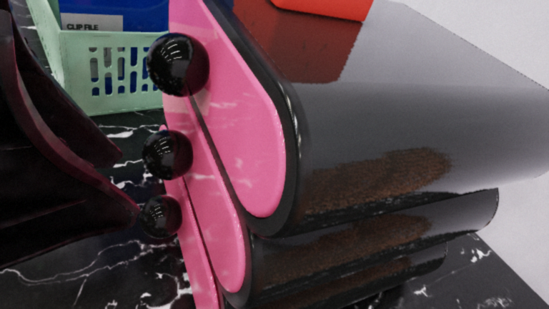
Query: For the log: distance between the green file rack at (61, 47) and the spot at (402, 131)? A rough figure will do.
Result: About 29 cm
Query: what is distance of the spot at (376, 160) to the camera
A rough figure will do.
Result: About 11 cm
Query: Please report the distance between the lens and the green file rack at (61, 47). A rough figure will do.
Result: About 28 cm
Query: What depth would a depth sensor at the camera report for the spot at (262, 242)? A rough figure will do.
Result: About 14 cm
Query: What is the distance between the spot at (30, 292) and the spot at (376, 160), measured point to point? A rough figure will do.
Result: About 23 cm
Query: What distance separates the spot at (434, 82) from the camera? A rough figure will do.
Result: About 15 cm
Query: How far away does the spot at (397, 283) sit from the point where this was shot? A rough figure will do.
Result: About 24 cm
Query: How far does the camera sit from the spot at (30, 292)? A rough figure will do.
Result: About 20 cm
